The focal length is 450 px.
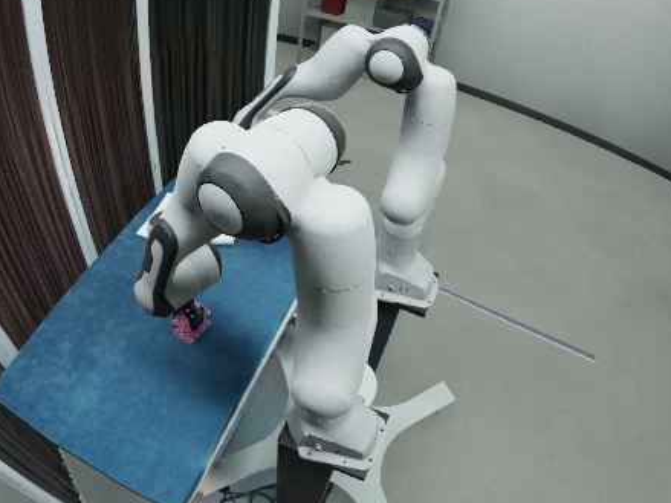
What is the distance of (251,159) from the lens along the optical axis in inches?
18.70

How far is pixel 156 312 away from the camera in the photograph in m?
0.777

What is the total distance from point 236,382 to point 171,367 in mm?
165

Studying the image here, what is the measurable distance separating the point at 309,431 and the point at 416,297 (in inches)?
20.78

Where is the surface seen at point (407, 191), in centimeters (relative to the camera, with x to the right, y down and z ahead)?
(15.5, -13.0, 97.2)

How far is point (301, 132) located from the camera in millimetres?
518

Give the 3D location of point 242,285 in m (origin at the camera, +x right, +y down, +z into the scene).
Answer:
(-0.258, 0.092, 1.236)

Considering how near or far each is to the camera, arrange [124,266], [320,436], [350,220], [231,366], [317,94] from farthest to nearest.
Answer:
[124,266] → [231,366] → [317,94] → [320,436] → [350,220]

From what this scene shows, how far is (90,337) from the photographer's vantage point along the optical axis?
104.8 centimetres

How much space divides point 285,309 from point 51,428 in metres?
0.679

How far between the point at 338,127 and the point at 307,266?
181 millimetres

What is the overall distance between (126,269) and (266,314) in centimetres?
44.1

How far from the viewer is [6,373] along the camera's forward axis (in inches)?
36.43

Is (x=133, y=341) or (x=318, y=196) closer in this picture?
(x=318, y=196)

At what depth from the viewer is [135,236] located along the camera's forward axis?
1.313 m

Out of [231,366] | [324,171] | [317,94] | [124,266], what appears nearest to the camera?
[324,171]

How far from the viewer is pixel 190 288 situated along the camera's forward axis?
807 mm

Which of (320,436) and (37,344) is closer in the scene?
(320,436)

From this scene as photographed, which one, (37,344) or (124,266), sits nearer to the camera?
(37,344)

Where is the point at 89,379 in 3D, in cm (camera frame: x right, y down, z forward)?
(-60.4, 30.4, 96.5)

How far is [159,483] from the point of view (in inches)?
32.51

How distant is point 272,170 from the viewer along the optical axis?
48.1cm

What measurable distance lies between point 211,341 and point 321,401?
55.1 cm
